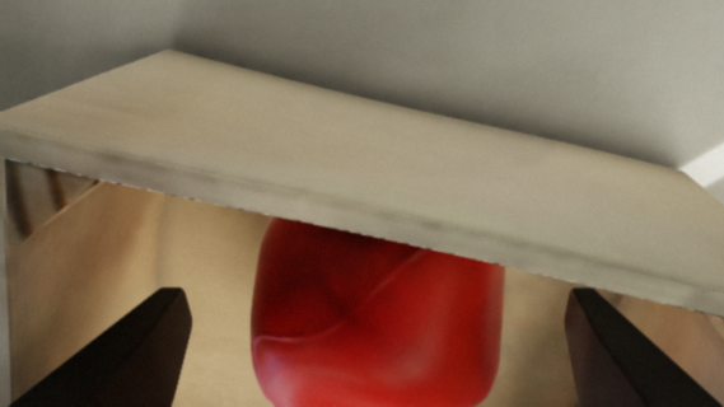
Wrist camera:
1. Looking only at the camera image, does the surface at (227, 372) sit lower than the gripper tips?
Yep
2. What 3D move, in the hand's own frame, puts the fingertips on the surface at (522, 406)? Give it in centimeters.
Right by 4.0 centimeters; down by 6.5 centimeters; forward by 2.5 centimeters
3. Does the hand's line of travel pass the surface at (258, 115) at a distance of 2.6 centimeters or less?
Nope
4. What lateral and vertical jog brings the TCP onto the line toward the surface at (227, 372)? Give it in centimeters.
Left by 4.6 centimeters; down by 5.2 centimeters
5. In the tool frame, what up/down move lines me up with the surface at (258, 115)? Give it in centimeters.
Up by 3.6 centimeters
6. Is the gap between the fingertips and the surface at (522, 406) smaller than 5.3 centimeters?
Nope
